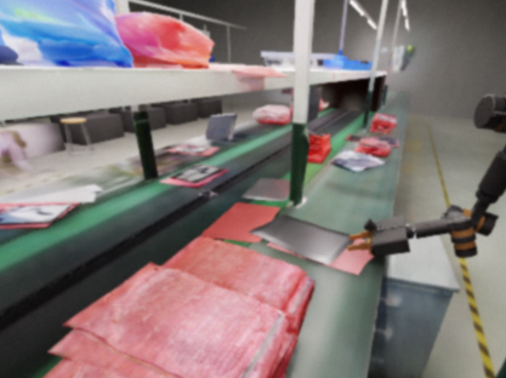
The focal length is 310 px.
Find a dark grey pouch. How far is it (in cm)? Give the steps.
Position in the image: (293, 235)
Endpoints: (261, 225), (343, 251)
Apparent size = sqrt((343 - 261)^2 + (251 - 225)^2) = 86 px
Real size: about 28.1 cm
Distance from the camera = focal length * real size / apparent size = 310 * 28.1 / 86 = 101.3 cm
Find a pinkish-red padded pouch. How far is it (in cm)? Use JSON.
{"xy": [170, 324], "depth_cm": 46.7}
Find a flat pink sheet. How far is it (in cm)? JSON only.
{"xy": [346, 259], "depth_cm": 87.2}
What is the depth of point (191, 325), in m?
0.474
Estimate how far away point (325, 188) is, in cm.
139.8
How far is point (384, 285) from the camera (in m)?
1.073
